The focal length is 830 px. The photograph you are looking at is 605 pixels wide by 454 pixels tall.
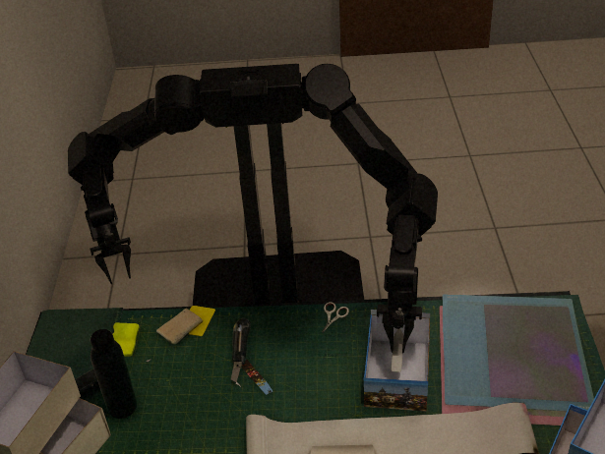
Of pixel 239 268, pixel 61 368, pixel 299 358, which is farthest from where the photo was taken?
pixel 239 268

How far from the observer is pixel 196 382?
6.635ft

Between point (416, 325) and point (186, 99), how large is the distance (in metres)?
0.821

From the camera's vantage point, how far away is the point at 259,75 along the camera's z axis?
2178 mm

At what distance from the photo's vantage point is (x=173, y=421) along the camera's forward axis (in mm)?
1940

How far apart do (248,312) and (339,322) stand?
0.243 metres

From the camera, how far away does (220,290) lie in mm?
3005

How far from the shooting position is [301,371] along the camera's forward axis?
79.88 inches

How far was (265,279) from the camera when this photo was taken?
2745 mm

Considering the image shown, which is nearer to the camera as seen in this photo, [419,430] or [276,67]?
[419,430]

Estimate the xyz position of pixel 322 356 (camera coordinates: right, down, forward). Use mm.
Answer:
(49, 319, 2063)

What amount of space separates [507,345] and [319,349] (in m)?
0.462

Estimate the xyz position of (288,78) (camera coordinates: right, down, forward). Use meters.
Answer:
(-0.036, -0.388, 2.165)

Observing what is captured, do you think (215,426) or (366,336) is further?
(366,336)

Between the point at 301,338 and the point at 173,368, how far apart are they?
0.324m

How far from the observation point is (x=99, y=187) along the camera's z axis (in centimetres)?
220.5

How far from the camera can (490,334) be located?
207.6 cm
